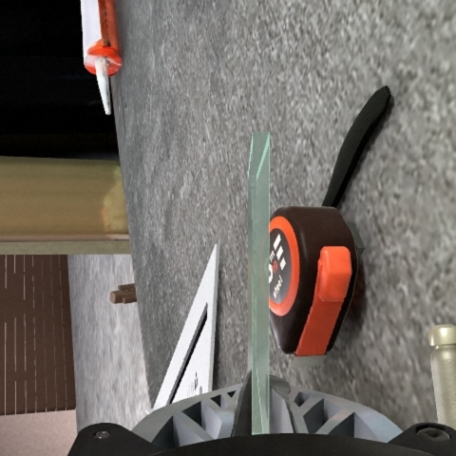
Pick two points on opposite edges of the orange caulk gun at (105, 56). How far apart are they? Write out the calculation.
Actual size ~ 5.5 cm
Edges: (83, 58), (121, 56)
Size in pixels = sqrt((121 - 83)**2 + (58 - 56)**2) = 38 px
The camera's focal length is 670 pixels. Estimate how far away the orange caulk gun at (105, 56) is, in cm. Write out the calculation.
Depth = focal length * actual size / size in pixels = 670 * 5.5 / 38 = 97.0 cm
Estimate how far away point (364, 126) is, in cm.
32.0
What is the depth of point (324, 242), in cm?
31.9
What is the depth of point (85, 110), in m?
2.00
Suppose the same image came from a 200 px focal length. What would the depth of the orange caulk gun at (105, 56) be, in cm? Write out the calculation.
Depth = focal length * actual size / size in pixels = 200 * 5.5 / 38 = 28.9 cm
